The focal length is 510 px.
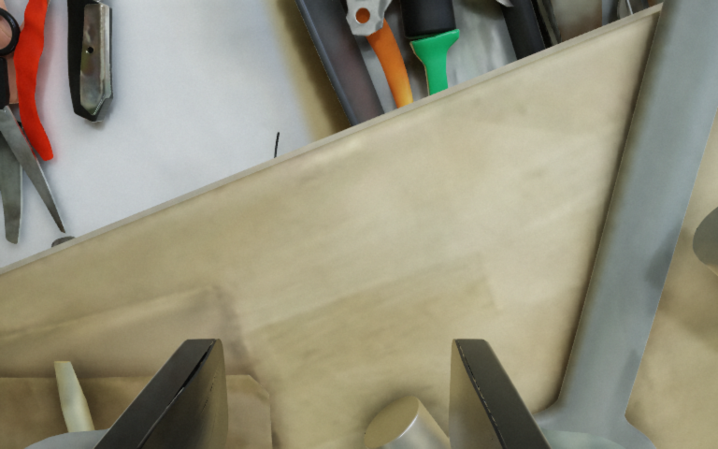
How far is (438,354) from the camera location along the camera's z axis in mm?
165

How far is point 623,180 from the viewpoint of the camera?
0.471ft

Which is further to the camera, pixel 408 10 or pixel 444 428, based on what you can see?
pixel 408 10

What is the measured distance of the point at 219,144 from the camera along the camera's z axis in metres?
0.334

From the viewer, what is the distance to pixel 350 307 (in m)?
0.160

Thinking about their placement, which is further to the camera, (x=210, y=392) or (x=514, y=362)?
(x=514, y=362)

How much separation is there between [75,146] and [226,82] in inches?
4.27

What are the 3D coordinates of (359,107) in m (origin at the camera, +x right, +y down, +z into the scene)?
(0.000, -0.067, 0.290)

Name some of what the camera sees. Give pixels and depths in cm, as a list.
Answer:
- black scissors (35, 173): 32.7 cm

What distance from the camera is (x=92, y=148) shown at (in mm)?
333

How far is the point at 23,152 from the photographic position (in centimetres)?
32.2

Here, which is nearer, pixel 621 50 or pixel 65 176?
pixel 621 50

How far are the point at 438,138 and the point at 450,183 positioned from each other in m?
0.014

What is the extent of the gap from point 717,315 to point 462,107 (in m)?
0.107

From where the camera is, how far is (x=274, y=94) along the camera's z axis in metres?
0.326

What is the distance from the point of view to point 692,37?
130mm

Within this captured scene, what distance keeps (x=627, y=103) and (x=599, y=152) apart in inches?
0.59

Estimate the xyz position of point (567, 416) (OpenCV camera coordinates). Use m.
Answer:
(0.066, 0.061, 0.162)
